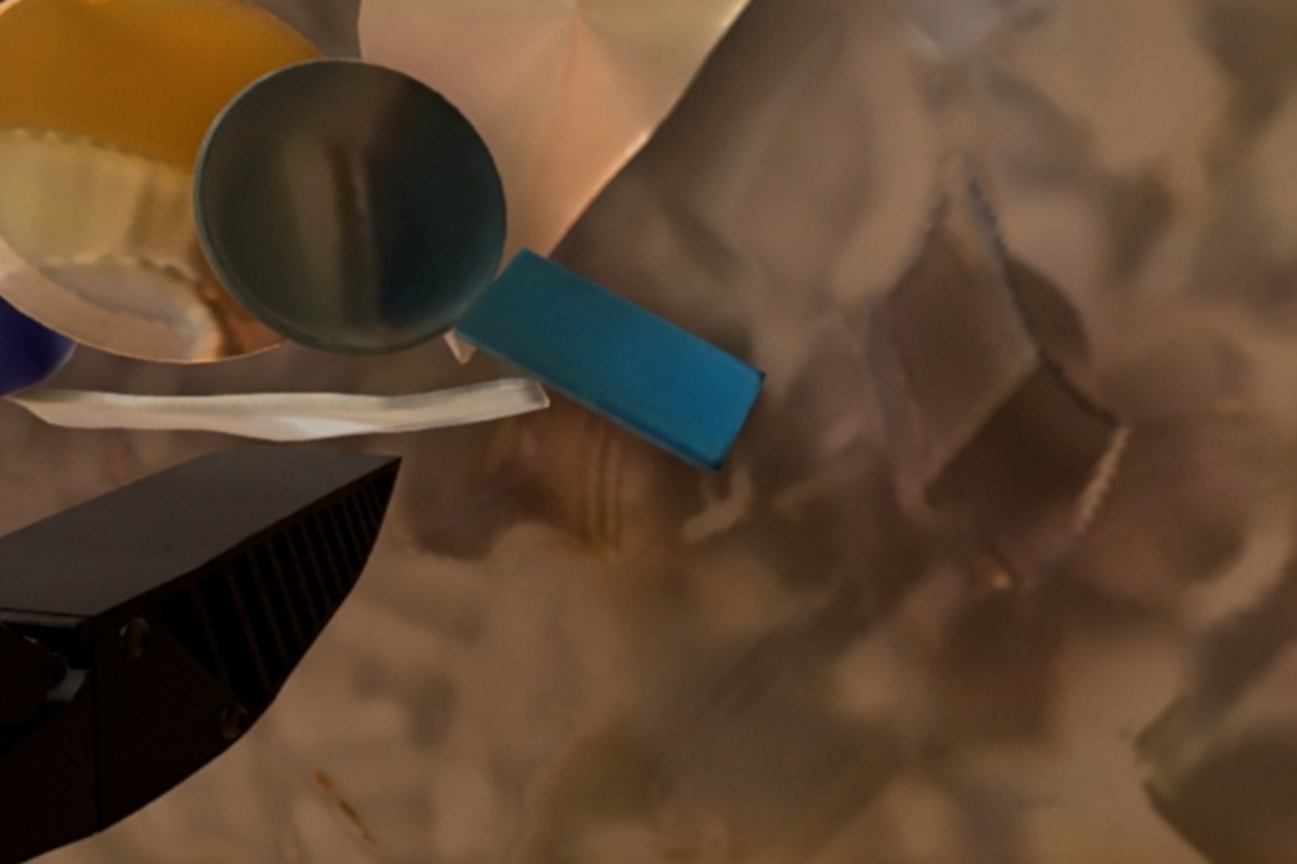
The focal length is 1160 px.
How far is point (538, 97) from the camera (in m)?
0.197
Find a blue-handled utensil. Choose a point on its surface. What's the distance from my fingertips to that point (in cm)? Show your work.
Where the fingertips would meet: pixel (344, 208), depth ~ 17.9 cm
Blue-handled utensil: pixel (340, 218), depth ~ 19.3 cm
Ahead = object depth - fingertip depth = 19.3 - 17.9 = 1.4 cm
Right of the fingertips ~ -0.6 cm
Down from the fingertips ~ 0.0 cm
Total distance = sqrt(ahead**2 + right**2 + down**2) = sqrt(1.4**2 + (-0.6)**2 + 0.0**2) = 1.5 cm
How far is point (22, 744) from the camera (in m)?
0.104
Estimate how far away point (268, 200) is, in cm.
18.7
